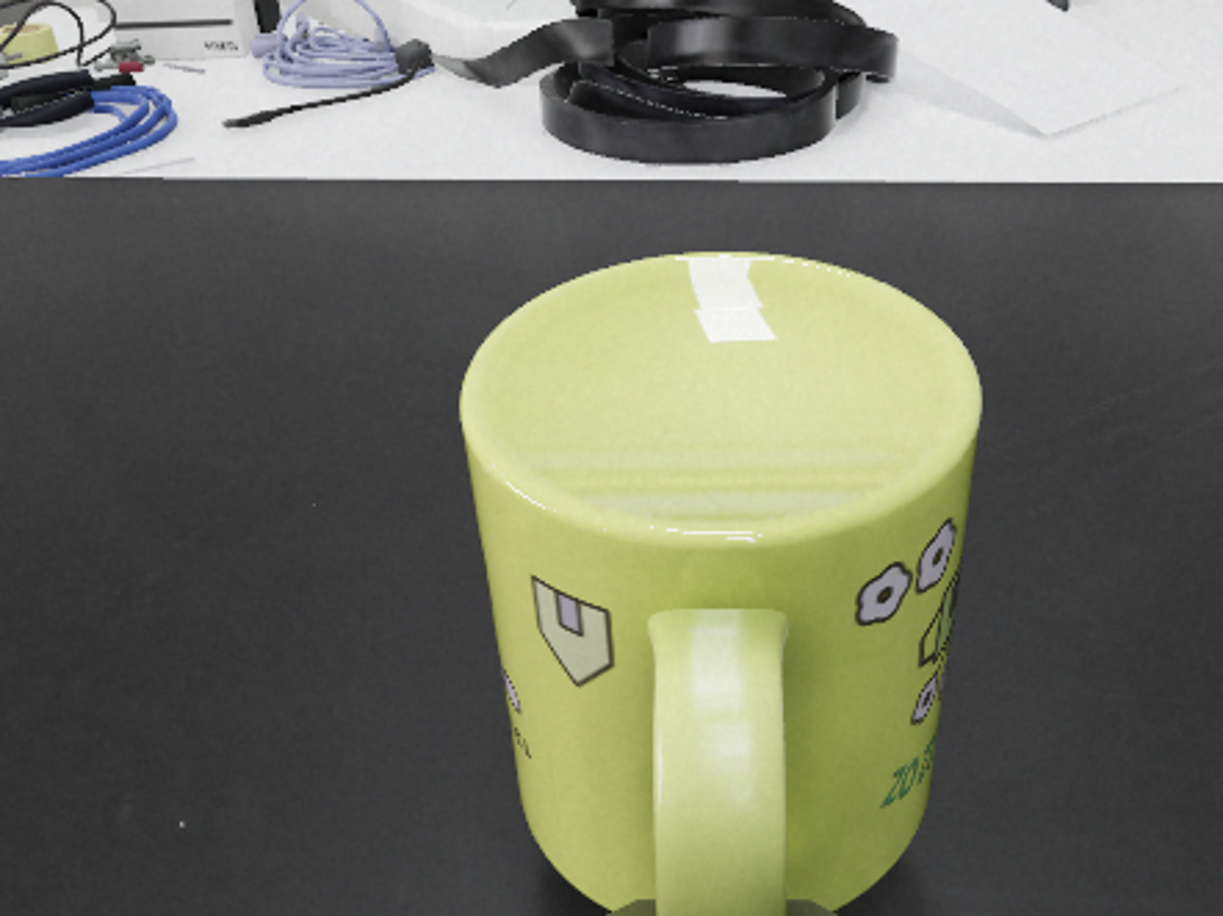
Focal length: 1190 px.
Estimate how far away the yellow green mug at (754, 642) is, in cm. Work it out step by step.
True size ~ 7.6 cm
Endpoints: (504, 682), (954, 612)
Size in pixels = sqrt((954 - 504)**2 + (682 - 612)**2) = 455 px
Depth = focal length * true size / size in pixels = 1190 * 7.6 / 455 = 19.9 cm
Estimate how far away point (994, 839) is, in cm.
27.5
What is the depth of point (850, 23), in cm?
75.2
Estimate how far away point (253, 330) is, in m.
0.493
